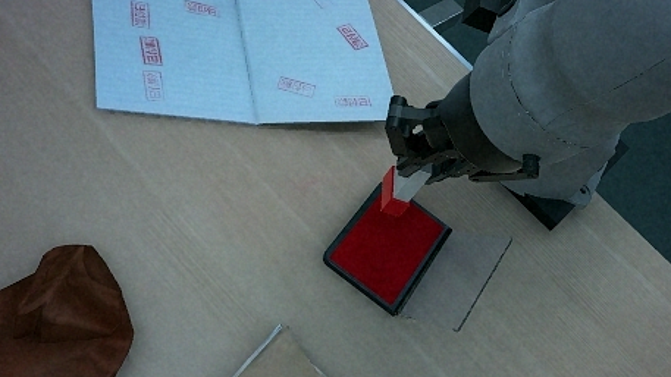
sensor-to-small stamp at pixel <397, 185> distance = 0.659 metres
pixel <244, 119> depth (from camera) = 0.735 metres
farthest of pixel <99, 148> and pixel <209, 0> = pixel <209, 0>
